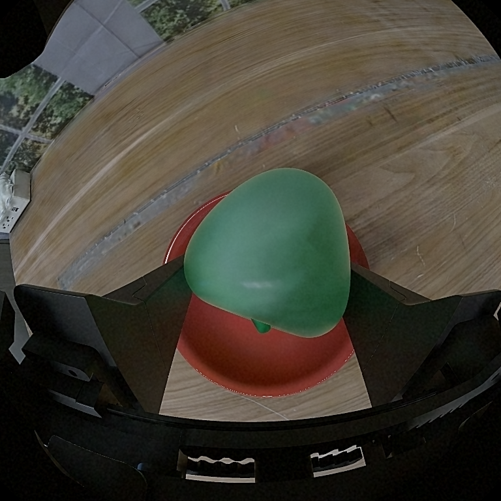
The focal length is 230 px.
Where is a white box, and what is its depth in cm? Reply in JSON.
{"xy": [12, 218], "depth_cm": 30.6}
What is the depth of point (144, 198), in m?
0.246
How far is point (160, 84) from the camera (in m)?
0.251
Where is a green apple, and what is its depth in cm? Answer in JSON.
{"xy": [266, 229], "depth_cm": 6.9}
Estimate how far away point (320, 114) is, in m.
0.207
